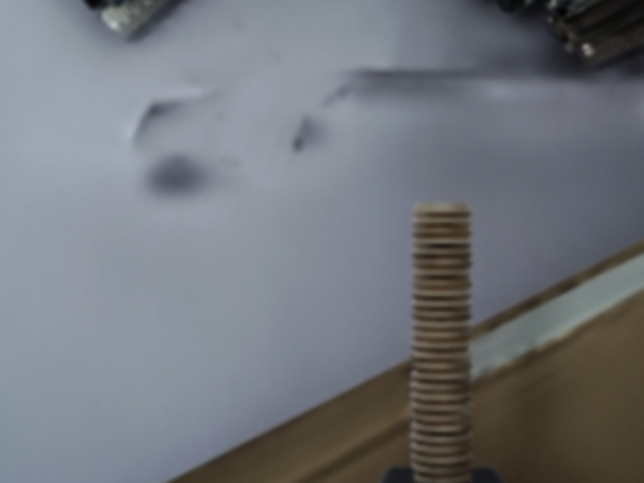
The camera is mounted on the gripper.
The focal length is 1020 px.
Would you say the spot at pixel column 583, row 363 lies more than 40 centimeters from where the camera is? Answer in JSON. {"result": false}
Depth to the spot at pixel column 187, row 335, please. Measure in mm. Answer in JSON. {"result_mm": 225}
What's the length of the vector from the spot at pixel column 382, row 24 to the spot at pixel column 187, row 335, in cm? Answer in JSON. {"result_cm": 8.3}
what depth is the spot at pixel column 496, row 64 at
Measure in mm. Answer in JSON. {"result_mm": 232}
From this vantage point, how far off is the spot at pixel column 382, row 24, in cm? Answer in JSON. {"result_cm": 23.6}
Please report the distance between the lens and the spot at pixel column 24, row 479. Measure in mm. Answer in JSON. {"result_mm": 222}
